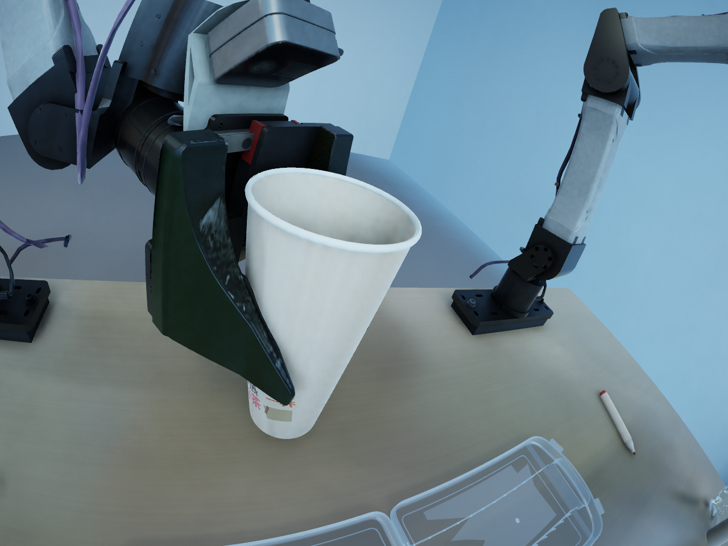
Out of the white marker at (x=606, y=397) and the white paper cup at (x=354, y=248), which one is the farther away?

I think the white marker.

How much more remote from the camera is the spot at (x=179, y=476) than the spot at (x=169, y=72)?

44 mm, approximately.

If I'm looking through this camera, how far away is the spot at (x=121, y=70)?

I'd say 133 mm.

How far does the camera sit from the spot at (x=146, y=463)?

Its depth is about 182 mm.

